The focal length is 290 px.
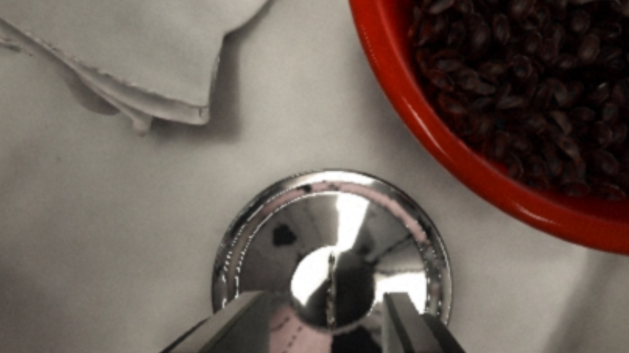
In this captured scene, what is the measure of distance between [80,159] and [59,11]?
7.3cm

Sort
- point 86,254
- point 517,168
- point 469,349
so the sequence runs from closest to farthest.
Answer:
point 517,168
point 469,349
point 86,254

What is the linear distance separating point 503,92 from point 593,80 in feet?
0.146

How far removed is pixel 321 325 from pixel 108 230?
9.8 cm

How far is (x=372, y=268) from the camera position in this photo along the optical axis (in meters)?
0.116

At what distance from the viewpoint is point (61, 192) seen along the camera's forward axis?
5.56 inches

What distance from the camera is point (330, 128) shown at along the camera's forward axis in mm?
128

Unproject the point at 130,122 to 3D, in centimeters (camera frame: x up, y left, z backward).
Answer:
(2.2, 7.5, -14.0)

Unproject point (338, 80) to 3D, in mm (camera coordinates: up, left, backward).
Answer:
(41, -13, -129)

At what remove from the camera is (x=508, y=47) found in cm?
10.0

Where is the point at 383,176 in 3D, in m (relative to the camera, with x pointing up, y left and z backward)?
(-0.001, -0.032, -0.122)

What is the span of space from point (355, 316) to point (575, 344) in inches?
3.54

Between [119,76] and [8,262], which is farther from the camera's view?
[8,262]

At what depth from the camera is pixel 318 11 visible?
0.437ft

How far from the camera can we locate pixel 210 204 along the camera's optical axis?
132mm

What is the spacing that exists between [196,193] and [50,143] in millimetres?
66

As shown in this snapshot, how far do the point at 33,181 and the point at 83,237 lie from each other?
0.032 m

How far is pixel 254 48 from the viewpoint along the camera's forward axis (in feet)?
0.444

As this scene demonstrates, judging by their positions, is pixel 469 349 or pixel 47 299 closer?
pixel 469 349

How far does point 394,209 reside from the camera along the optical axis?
0.390 feet

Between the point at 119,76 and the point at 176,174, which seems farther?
the point at 176,174

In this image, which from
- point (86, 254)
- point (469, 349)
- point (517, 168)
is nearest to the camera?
point (517, 168)

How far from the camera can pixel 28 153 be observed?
0.475 feet
